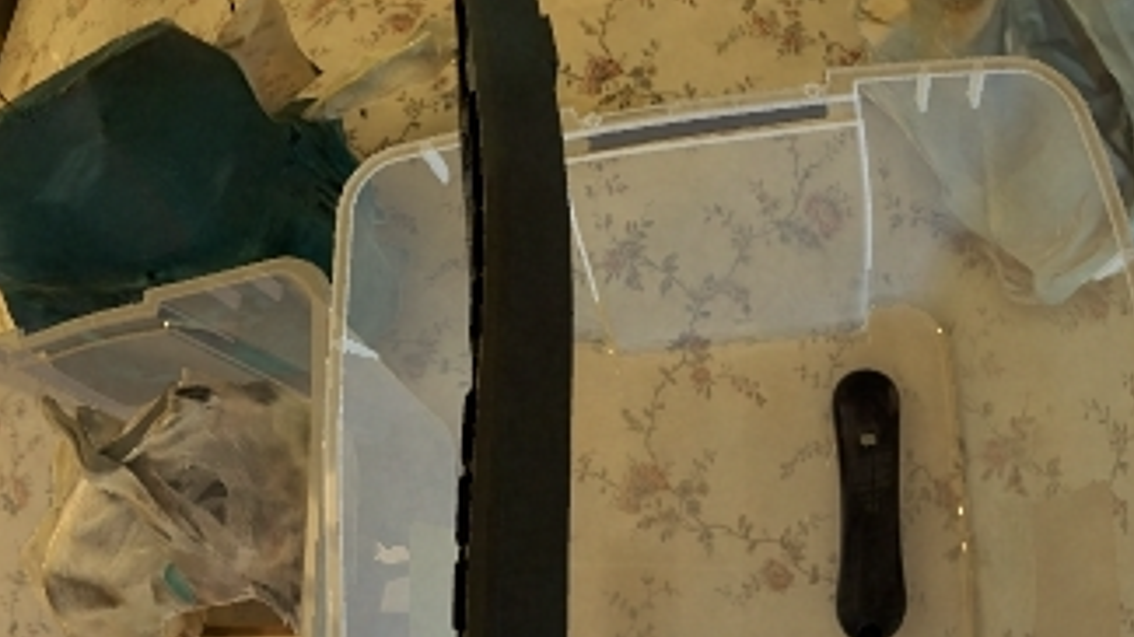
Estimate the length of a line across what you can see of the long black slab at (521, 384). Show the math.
Real span ~ 2.2 cm
Edge pixels: (472, 384), (573, 385)
Span in pixels = sqrt((573 - 472)**2 + (385 - 384)**2) = 101 px
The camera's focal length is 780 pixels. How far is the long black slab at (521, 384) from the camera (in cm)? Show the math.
Depth = focal length * real span / span in pixels = 780 * 2.2 / 101 = 17.0 cm
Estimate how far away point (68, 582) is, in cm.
47.6
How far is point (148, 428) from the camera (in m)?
0.45
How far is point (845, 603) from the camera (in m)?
0.48
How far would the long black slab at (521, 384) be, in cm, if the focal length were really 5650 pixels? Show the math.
Depth = focal length * real span / span in pixels = 5650 * 2.2 / 101 = 123.1 cm
